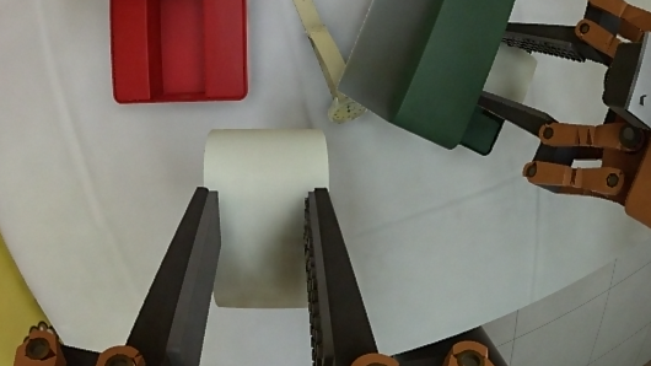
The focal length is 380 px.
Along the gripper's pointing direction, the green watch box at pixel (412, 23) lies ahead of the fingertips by 6.8 cm.
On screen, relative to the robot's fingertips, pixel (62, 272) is lower.
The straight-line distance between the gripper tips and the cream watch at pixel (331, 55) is 16.9 cm.
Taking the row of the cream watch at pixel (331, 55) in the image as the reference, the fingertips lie below it.
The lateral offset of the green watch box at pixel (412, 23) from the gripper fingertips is 6.8 cm to the right.
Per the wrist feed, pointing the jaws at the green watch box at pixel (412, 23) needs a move up.
